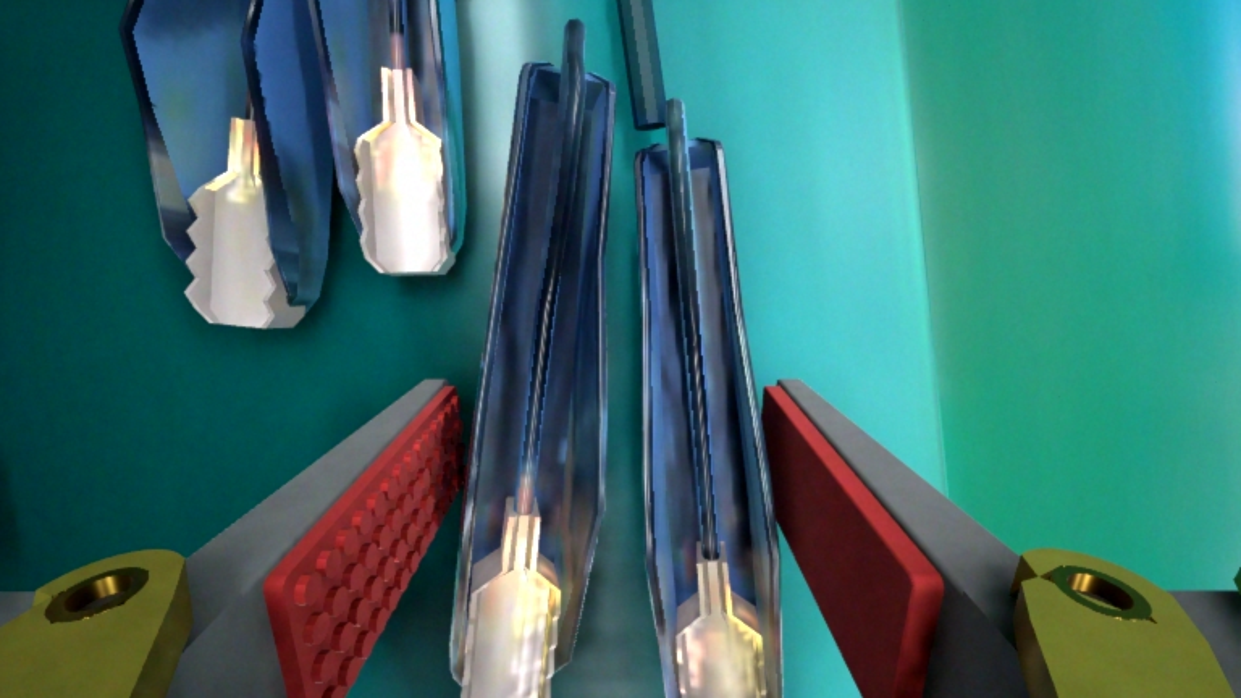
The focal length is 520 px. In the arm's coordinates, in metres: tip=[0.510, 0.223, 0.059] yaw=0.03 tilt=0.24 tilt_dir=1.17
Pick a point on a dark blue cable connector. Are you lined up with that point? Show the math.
Dark blue cable connector: pixel (377, 109)
Where the gripper would land: (604, 405)
Error right in the picture ≈ -0.053 m
Error up in the picture ≈ 0.073 m
Picture right, in the arm's axes = (cos(yaw), sin(yaw)) = (cos(0.03), sin(0.03)) = (1.000, 0.030)
Picture up, in the arm's axes = (-sin(yaw), cos(yaw)) = (-0.030, 1.000)
Move = error right × picture right + error up × picture up = -0.053 × (1.000, 0.030) + 0.073 × (-0.030, 1.000) = (-0.055, 0.071) m
New position = tip + move = (0.510, 0.223) + (-0.055, 0.071) = (0.455, 0.294) m
Length of the move = √((-0.055)² + 0.071²) = 0.090 m
Lined up (within 0.02 m)? 0.090 ≥ 0.02, so no
